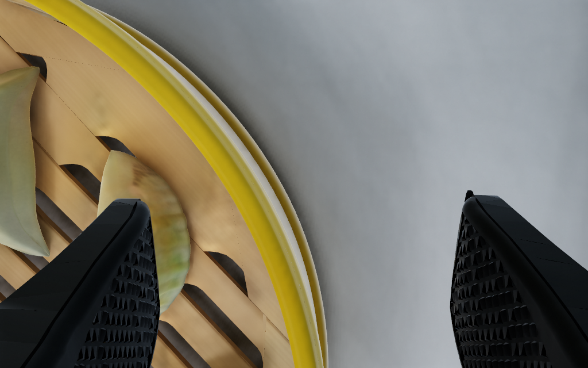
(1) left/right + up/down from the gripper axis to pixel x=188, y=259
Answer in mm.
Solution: Left 33 millimeters / down 57 millimeters
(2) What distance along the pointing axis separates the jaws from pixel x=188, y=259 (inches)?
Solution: 2.7 inches
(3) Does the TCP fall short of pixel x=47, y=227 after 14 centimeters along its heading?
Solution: No
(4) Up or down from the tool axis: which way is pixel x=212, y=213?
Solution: Down
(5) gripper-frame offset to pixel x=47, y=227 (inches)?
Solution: Left 3.0 inches / down 2.0 inches / forward 3.0 inches
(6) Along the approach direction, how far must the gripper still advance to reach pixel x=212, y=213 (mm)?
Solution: 77 millimeters
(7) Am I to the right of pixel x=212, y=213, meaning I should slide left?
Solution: Yes
